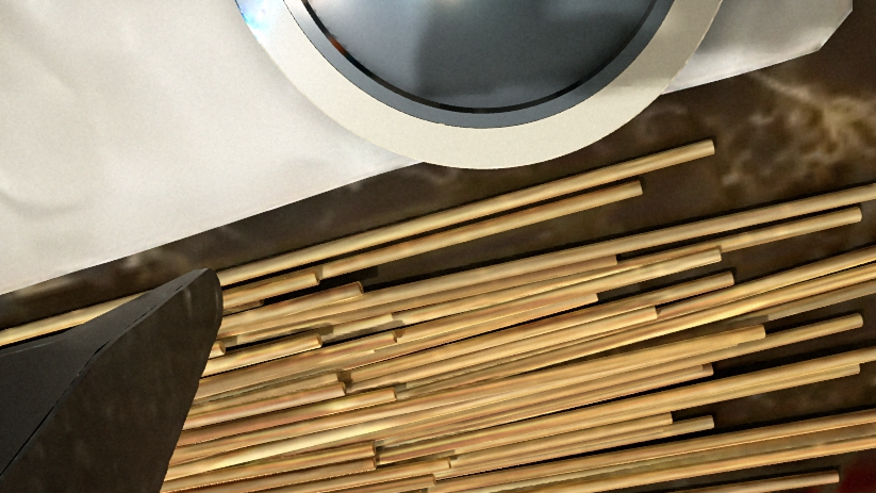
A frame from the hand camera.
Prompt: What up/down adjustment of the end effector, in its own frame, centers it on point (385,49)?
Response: Up: 1.7 cm

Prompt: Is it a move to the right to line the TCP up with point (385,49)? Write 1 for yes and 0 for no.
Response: 0

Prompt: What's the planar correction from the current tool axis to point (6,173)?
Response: Left: 11.6 cm and down: 1.1 cm

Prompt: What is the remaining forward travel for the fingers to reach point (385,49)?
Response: About 5.0 cm

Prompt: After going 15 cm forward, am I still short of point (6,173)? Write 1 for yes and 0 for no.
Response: 0

